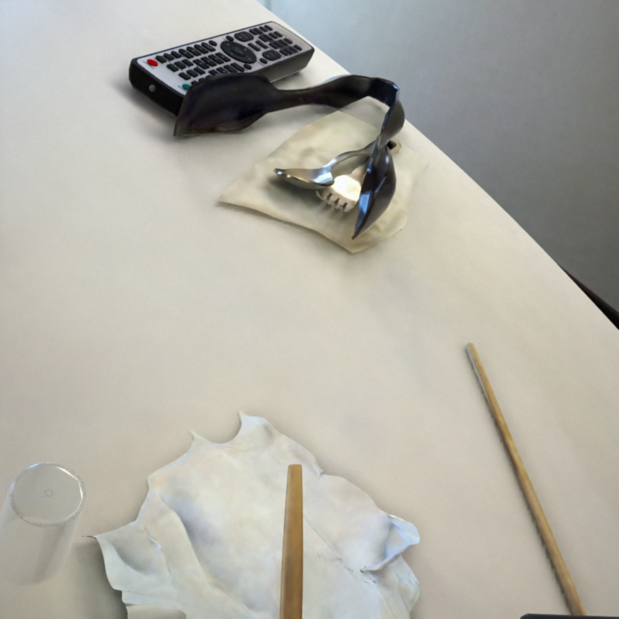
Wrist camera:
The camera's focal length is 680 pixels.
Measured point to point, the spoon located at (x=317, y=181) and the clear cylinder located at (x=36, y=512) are 320 mm apart.
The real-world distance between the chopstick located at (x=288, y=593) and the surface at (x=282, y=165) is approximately 363 mm.
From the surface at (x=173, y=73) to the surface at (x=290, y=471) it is 373 mm.
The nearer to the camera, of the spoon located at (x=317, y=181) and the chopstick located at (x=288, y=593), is the chopstick.
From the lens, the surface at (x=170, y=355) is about 309 mm away.
